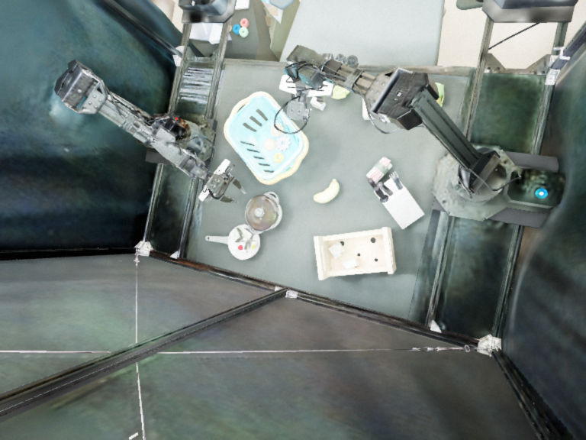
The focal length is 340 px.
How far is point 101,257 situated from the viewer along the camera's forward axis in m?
1.123

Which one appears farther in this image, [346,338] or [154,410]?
[346,338]

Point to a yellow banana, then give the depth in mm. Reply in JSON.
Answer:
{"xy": [328, 195], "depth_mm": 1062}

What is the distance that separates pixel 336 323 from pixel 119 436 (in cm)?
62.6

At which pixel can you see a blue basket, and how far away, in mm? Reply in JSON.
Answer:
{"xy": [266, 101], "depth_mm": 1056}

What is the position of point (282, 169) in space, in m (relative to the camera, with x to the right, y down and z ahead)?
(-0.031, -0.150, 1.018)

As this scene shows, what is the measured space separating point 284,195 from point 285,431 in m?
0.804

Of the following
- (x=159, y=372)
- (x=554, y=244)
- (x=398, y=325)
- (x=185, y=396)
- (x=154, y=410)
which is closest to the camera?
(x=154, y=410)

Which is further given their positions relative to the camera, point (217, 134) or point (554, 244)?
point (217, 134)

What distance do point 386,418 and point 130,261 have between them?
0.957 meters

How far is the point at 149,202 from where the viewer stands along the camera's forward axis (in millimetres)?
1313

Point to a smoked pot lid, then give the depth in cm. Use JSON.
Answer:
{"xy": [262, 209], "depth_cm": 109.5}

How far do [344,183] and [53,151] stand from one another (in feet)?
2.812

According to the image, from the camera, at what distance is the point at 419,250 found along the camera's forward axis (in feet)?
3.275

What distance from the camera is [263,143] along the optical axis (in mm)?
1158

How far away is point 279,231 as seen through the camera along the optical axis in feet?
3.769

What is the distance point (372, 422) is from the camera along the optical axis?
18.76 inches

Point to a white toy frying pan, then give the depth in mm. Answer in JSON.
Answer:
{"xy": [232, 246], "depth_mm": 1191}

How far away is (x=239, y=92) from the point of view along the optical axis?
1.227 m

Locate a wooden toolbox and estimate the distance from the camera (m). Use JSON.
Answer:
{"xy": [384, 261], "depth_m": 1.022}

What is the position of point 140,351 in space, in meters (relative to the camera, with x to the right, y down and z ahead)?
(-0.225, 0.194, 0.505)

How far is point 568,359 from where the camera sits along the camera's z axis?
1.732 ft
